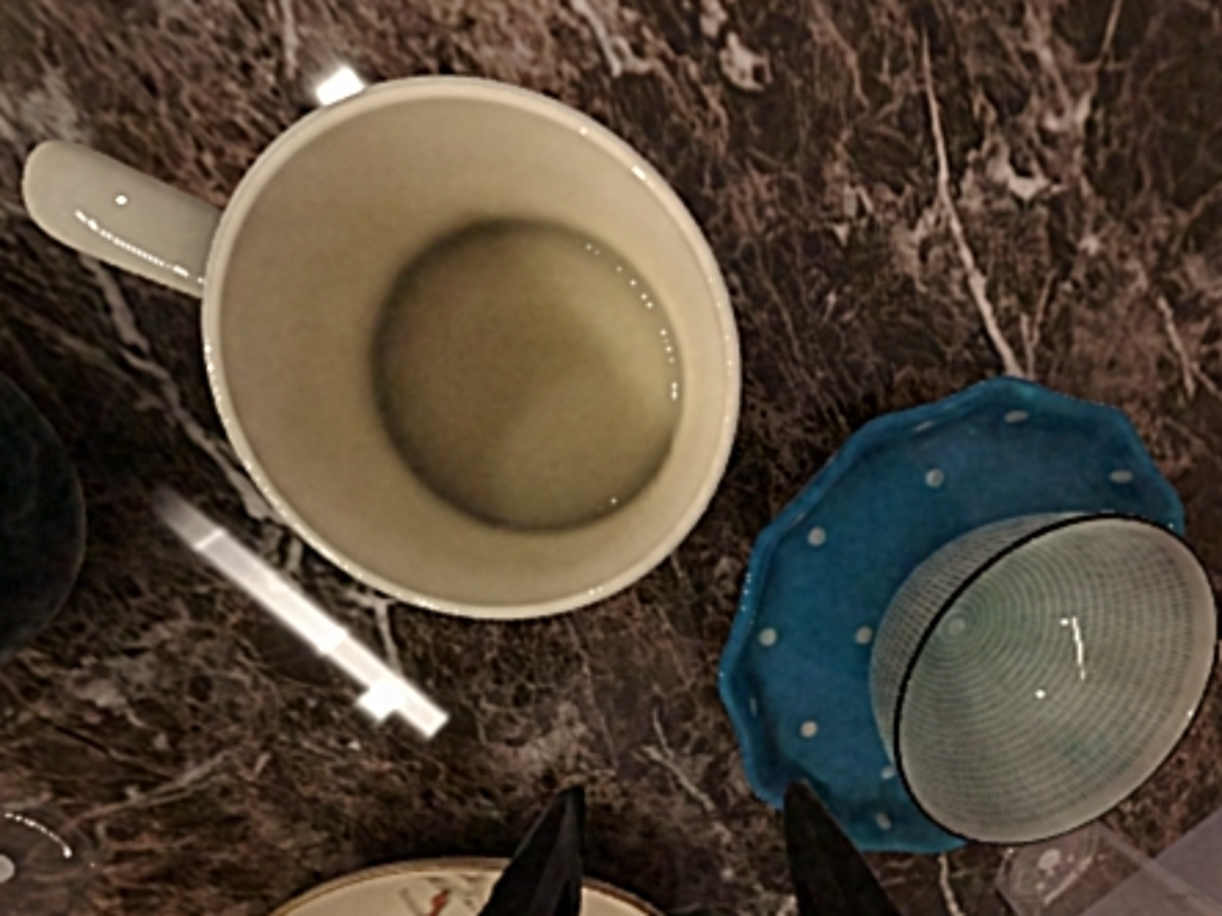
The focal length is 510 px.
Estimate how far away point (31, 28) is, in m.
0.127
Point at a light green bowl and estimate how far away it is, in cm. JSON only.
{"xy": [983, 729], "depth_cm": 19.9}
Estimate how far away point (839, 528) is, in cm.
19.2
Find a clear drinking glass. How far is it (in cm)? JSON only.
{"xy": [1113, 914], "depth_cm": 22.3}
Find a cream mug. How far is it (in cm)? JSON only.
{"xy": [384, 291], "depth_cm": 14.5}
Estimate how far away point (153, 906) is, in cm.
19.3
